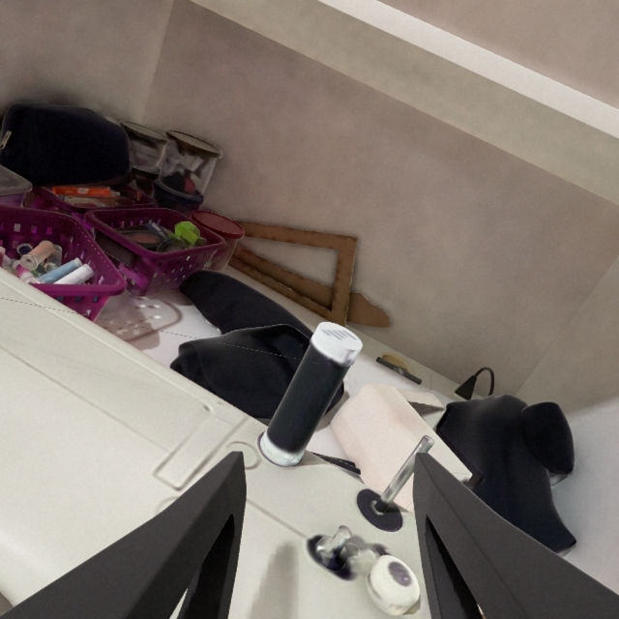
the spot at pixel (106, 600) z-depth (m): 0.056
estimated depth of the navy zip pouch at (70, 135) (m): 0.648
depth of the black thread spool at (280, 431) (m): 0.173
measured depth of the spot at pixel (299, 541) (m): 0.150
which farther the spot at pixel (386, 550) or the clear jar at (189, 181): clear jar at (189, 181)
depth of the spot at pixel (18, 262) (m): 0.541
